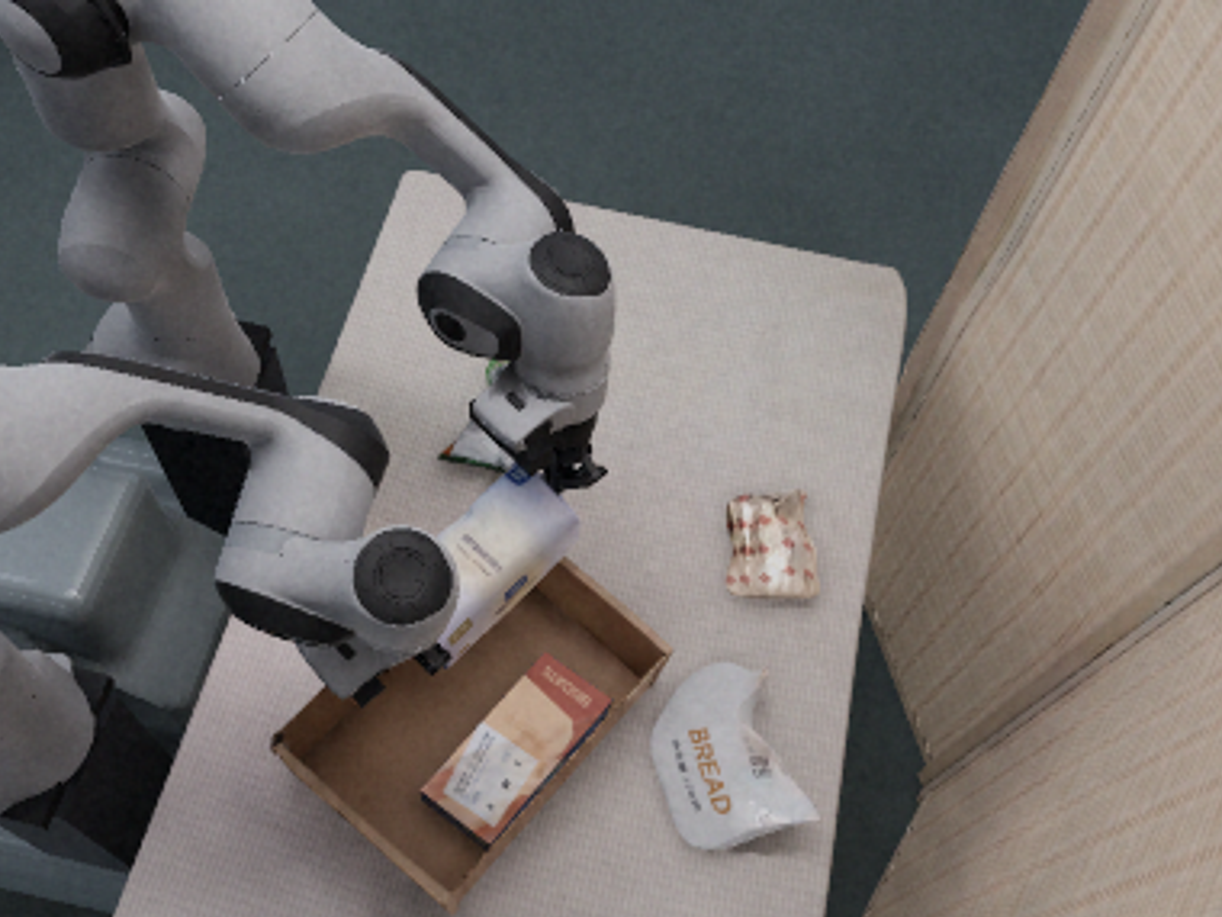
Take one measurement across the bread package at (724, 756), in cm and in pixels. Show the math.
True span ≈ 20.0 cm
Edge pixels: (695, 672), (752, 836)
Apparent span = √((752 − 695)² + (836 − 672)²) = 174 px
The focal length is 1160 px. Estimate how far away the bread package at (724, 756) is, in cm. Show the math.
Depth = focal length × true span / apparent span = 1160 × 20.0 / 174 = 133.3 cm
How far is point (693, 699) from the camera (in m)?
1.344
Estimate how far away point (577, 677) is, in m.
1.314
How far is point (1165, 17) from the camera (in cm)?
119.0
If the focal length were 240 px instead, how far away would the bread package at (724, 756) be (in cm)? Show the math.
Depth = focal length × true span / apparent span = 240 × 20.0 / 174 = 27.6 cm
